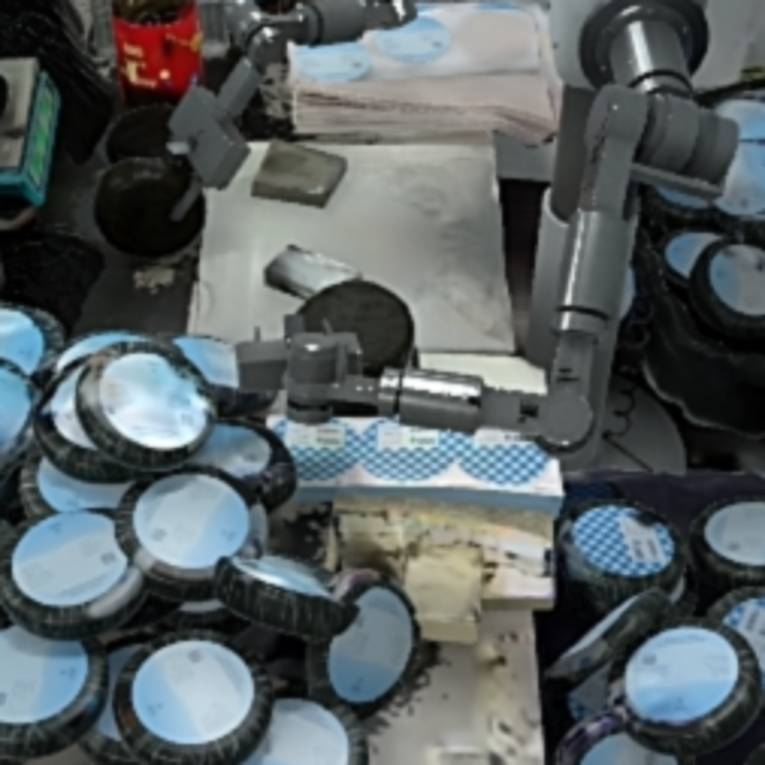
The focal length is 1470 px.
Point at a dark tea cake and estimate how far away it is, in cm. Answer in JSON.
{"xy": [152, 234], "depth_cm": 248.0}
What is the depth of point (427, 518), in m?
2.102
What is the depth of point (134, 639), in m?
1.937
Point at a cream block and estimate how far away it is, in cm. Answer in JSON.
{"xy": [445, 569], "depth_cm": 198.3}
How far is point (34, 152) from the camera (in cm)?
254.2
